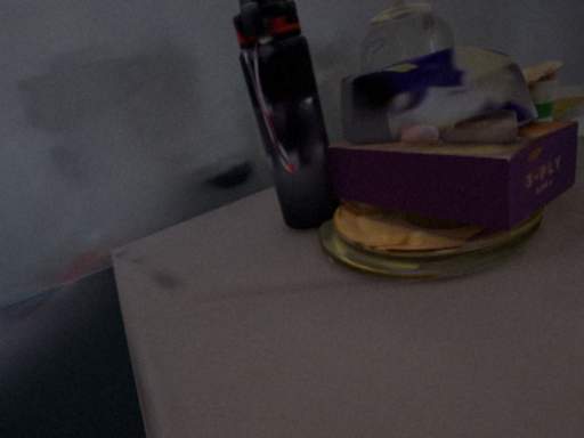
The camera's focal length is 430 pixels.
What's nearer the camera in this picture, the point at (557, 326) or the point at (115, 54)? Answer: The point at (557, 326).
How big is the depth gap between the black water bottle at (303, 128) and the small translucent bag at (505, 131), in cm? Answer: 11.3 centimetres.
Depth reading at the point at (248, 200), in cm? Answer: 72.2 centimetres.
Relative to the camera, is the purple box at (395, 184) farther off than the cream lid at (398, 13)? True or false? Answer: False.
